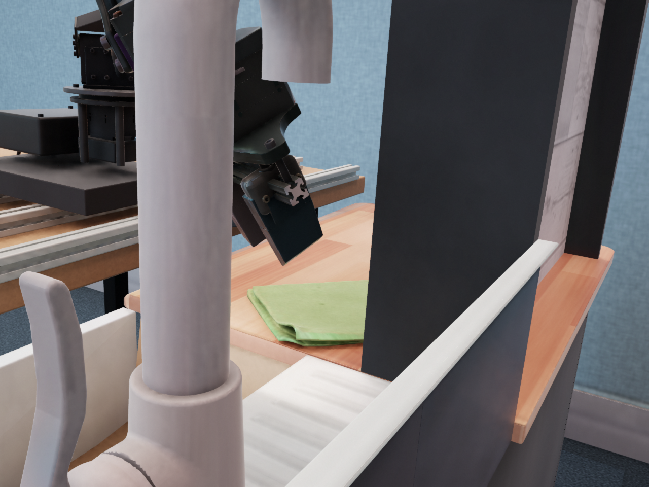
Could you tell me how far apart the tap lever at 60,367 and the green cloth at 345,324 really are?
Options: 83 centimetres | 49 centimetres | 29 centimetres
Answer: 29 centimetres
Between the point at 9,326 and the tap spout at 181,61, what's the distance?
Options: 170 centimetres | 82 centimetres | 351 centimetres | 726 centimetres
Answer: 170 centimetres
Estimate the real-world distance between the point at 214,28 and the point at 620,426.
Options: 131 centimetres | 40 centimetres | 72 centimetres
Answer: 131 centimetres
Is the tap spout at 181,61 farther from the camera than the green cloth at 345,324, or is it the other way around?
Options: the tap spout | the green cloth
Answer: the green cloth
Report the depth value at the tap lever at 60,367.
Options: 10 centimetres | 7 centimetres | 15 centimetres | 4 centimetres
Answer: 15 centimetres
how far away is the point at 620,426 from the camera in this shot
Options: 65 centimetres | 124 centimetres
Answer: 124 centimetres
